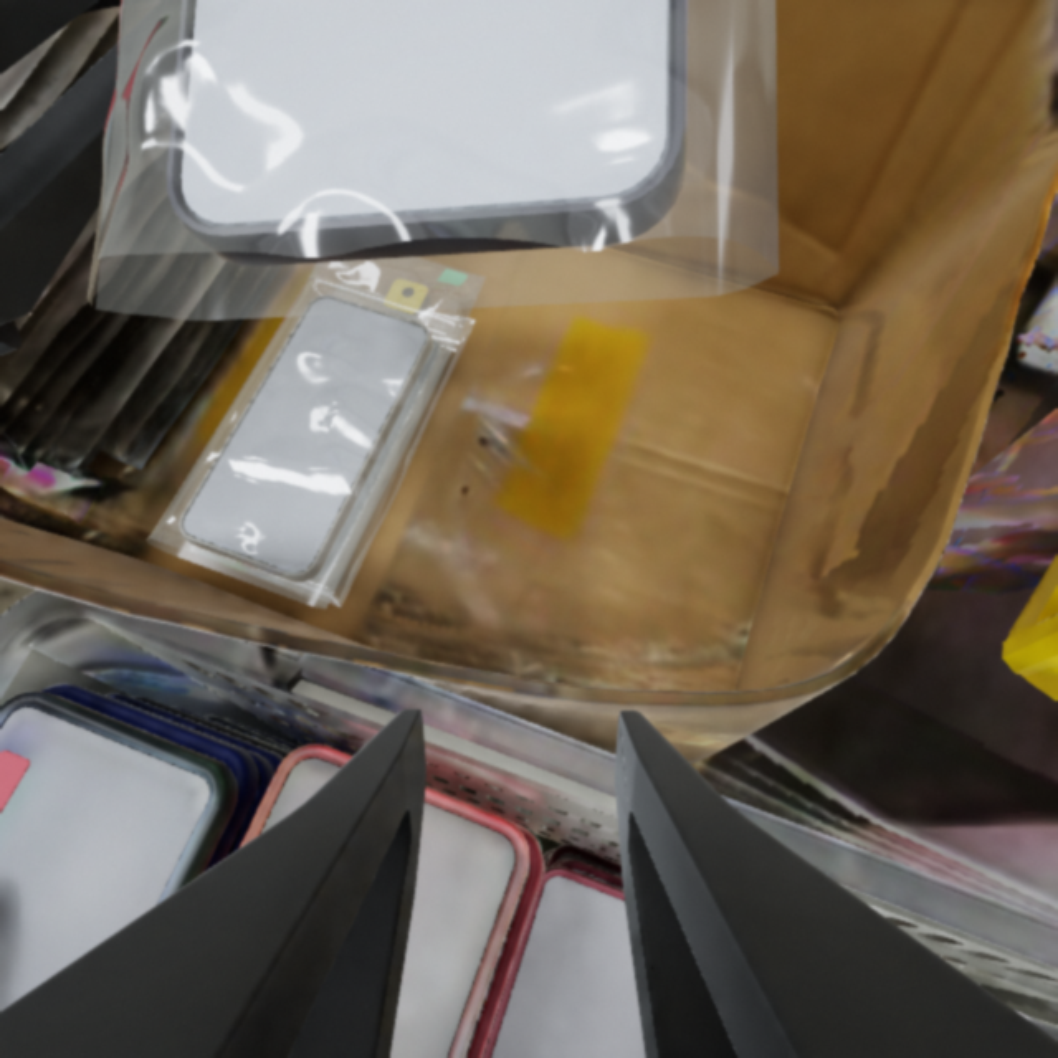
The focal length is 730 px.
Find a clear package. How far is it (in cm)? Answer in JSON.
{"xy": [311, 386], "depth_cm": 38.4}
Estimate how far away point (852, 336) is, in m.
0.397
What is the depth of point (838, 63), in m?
0.321
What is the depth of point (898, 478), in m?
0.283
